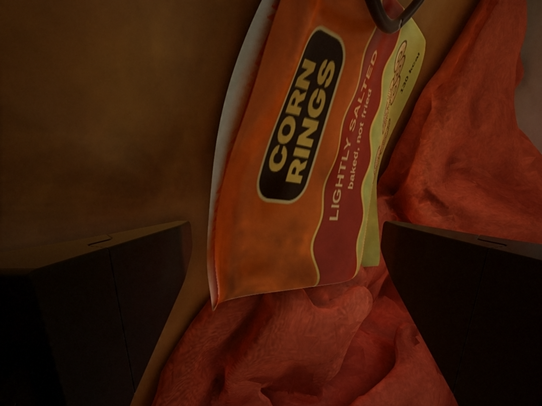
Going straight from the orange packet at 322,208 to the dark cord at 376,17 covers 7.0 cm.
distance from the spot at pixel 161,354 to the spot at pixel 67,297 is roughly 12.1 cm
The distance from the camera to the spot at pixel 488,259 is 7.5 cm.
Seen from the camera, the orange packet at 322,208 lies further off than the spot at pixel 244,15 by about 3.7 cm.
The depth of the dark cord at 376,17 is 11.9 cm.
